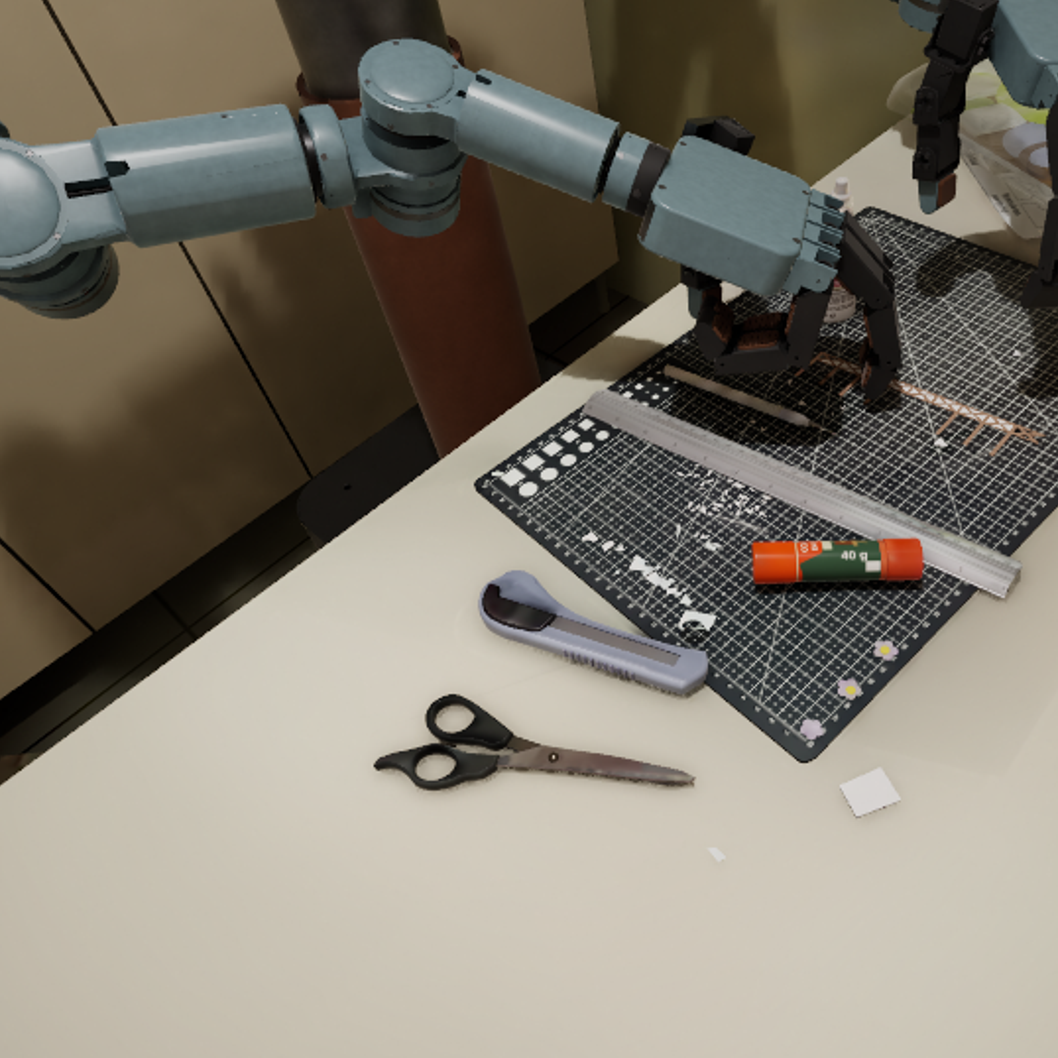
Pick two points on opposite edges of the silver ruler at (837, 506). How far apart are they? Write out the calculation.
True size ≈ 31.1 cm
Opposite edges: (586, 401), (1014, 581)
Size in pixels = √((1014 - 586)² + (581 - 401)²) = 464 px
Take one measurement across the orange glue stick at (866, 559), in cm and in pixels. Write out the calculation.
True size ≈ 7.1 cm
Opposite edges: (796, 561), (924, 558)
Size in pixels = √((924 - 796)² + (561 - 558)²) = 128 px
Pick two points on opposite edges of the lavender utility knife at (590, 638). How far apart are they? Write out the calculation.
True size ≈ 14.6 cm
Opposite edges: (481, 590), (697, 686)
Size in pixels = √((697 - 481)² + (686 - 590)²) = 236 px
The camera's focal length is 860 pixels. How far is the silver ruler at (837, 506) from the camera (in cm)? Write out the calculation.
Depth = focal length × true size / size in pixels = 860 × 31.1 / 464 = 57.6 cm
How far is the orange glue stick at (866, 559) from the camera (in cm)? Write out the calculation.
Depth = focal length × true size / size in pixels = 860 × 7.1 / 128 = 47.7 cm
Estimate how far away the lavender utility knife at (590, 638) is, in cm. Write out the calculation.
Depth = focal length × true size / size in pixels = 860 × 14.6 / 236 = 53.2 cm
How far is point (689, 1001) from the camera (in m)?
0.38
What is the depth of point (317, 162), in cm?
52.2
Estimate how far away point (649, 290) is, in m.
1.92
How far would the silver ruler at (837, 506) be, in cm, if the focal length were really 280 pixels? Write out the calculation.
Depth = focal length × true size / size in pixels = 280 × 31.1 / 464 = 18.8 cm
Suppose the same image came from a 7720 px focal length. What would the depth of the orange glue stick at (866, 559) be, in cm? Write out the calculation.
Depth = focal length × true size / size in pixels = 7720 × 7.1 / 128 = 428.2 cm
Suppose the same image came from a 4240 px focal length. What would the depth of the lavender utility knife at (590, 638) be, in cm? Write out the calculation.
Depth = focal length × true size / size in pixels = 4240 × 14.6 / 236 = 262.3 cm
